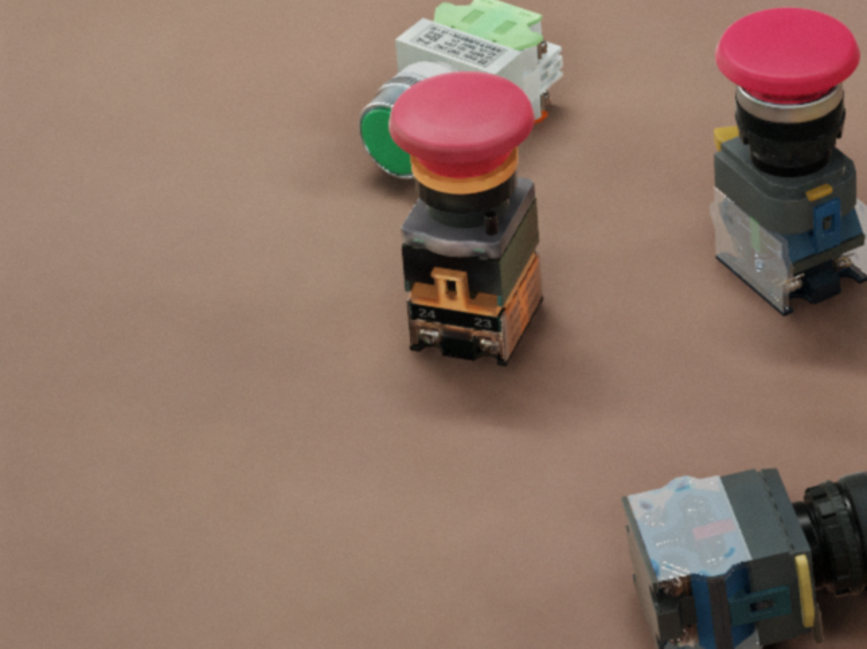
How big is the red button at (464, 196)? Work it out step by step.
Real size ≈ 8.2 cm
Opposite edges: (459, 71), (472, 361)
Apparent size = sqrt((472 - 459)^2 + (361 - 71)^2) = 290 px
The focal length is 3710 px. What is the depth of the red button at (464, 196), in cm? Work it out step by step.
Depth = focal length * real size / apparent size = 3710 * 8.2 / 290 = 104.9 cm
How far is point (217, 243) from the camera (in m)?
1.07
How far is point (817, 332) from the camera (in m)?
1.02
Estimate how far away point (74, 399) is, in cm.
101.2
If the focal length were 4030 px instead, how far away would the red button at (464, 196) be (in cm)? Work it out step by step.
Depth = focal length * real size / apparent size = 4030 * 8.2 / 290 = 114.0 cm
